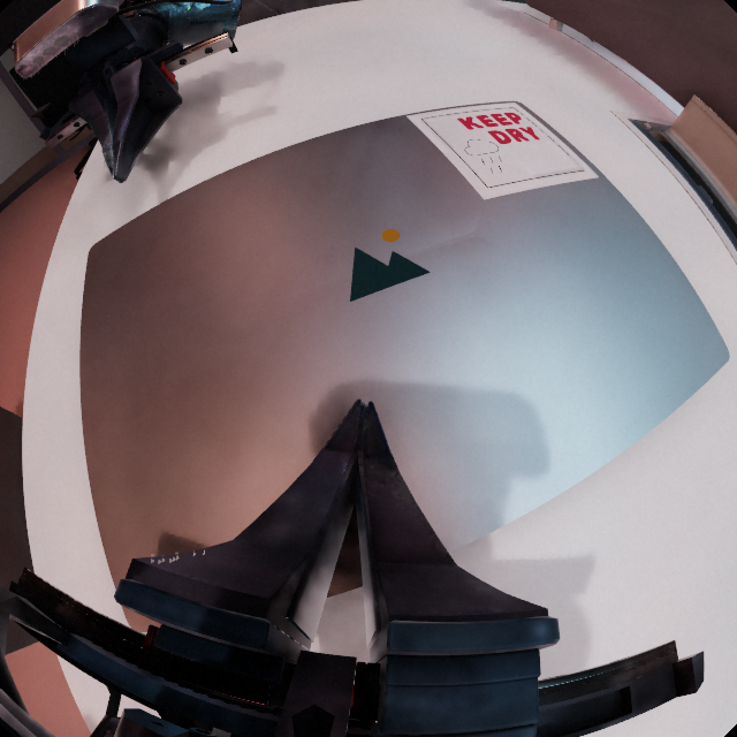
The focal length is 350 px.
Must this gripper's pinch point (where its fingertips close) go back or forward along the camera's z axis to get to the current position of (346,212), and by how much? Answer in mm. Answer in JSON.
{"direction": "forward", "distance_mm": 44}

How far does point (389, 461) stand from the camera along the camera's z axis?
0.283ft

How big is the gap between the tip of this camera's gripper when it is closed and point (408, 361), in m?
0.029

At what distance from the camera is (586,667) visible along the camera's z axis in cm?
9.8

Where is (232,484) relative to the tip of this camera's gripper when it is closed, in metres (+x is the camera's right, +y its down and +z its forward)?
(-0.049, 0.028, 0.005)

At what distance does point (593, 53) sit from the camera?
0.295 meters

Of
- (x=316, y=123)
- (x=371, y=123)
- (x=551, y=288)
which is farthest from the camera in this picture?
(x=316, y=123)

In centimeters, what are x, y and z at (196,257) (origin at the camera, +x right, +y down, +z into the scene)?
(-8.6, -5.6, 15.6)

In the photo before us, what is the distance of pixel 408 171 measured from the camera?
0.543 feet

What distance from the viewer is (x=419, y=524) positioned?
0.069 m

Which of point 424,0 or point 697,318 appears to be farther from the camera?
point 424,0

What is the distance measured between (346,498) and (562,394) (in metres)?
0.090

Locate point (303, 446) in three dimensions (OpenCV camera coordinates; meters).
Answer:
(-0.023, 0.027, 0.121)

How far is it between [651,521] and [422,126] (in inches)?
9.93

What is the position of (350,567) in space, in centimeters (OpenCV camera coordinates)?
(-0.6, 6.7, 10.6)

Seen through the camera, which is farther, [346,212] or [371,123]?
[371,123]

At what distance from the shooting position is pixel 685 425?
0.132 meters

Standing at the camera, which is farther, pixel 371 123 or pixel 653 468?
pixel 371 123

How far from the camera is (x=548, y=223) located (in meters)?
0.148

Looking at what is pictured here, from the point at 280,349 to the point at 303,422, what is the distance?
1.21 inches

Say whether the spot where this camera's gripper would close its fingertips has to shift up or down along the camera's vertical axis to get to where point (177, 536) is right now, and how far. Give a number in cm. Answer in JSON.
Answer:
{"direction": "down", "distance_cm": 5.0}

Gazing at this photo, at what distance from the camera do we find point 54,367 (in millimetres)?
171

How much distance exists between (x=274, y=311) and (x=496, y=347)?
90 mm

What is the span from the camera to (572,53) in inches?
11.29

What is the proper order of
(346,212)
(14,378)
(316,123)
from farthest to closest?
(14,378), (316,123), (346,212)

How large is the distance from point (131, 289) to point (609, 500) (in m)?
0.256

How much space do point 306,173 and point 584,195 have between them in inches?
6.12
